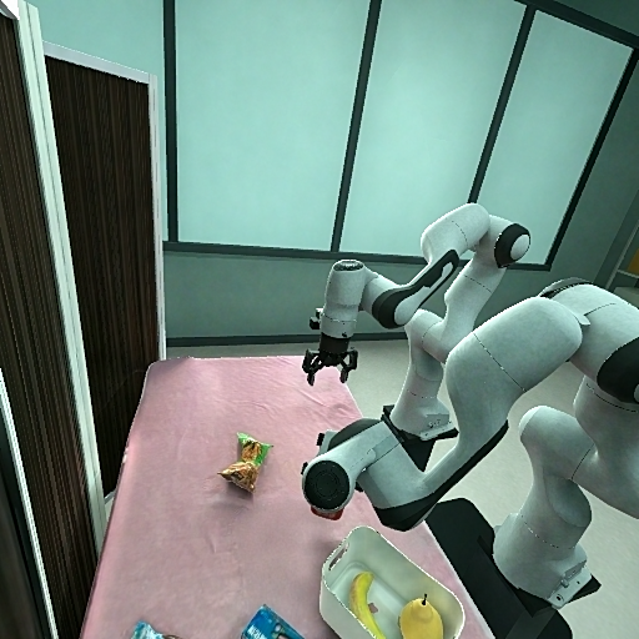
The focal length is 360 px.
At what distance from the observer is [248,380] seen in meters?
1.372

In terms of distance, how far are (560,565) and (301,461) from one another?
0.635 metres

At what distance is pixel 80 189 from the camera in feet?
3.519

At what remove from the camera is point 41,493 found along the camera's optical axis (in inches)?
24.53

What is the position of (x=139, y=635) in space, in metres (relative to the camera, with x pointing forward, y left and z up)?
(0.626, 0.310, -0.544)

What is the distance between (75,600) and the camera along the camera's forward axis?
86.2cm

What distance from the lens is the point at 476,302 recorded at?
1.052 metres

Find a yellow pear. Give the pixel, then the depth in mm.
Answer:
[417, 612], 650 mm

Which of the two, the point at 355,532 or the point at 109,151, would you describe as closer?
the point at 355,532

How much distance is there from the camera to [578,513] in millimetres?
714

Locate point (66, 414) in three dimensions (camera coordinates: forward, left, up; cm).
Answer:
(84.5, 58.7, -22.2)

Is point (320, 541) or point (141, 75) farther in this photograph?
point (141, 75)

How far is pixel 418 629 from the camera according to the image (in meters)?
0.650

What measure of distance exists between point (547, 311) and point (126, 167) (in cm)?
126.0

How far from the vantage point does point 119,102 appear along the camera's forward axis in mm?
1099

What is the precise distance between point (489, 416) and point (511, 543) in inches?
20.32

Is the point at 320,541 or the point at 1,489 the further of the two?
the point at 320,541

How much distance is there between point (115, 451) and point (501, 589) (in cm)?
141.4
